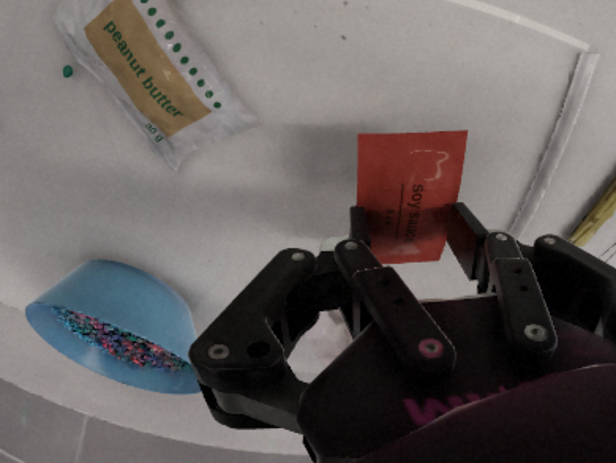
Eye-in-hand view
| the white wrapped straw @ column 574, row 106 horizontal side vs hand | right |
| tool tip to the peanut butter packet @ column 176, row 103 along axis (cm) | 1 |
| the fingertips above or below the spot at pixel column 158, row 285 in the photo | above |
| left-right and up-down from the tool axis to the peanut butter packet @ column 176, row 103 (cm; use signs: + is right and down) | (-11, -6) |
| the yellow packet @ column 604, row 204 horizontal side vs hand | right |
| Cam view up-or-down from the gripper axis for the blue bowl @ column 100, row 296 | down |
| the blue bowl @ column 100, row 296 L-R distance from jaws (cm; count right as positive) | -20 |
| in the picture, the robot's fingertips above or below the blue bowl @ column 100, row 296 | above |
